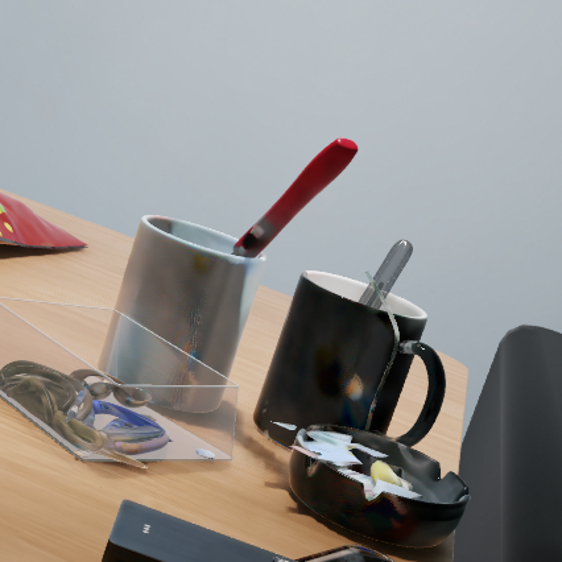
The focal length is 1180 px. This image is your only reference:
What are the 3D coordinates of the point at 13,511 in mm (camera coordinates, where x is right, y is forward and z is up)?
(-109, 479, -94)

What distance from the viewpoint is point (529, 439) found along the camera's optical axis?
1109 millimetres

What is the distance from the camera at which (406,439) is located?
66.0cm

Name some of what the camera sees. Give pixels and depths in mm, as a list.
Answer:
- paper scraps (333,442): 632 mm
- black mug (351,359): 663 mm
- clear plastic box (37,360): 585 mm
- black tv remote (185,561): 422 mm

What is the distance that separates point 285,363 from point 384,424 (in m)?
0.067

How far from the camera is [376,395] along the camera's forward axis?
0.664m

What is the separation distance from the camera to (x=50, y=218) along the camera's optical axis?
3.673 ft

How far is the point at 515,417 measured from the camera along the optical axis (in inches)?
48.03

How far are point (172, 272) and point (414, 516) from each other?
0.625 ft

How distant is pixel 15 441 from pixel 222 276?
164mm

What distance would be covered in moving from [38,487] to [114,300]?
15.10 inches

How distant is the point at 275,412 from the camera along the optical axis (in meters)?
0.682

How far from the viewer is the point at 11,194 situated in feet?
3.849

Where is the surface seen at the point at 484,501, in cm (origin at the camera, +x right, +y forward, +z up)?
(19.3, 114.3, -21.0)

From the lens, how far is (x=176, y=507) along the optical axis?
54.1cm
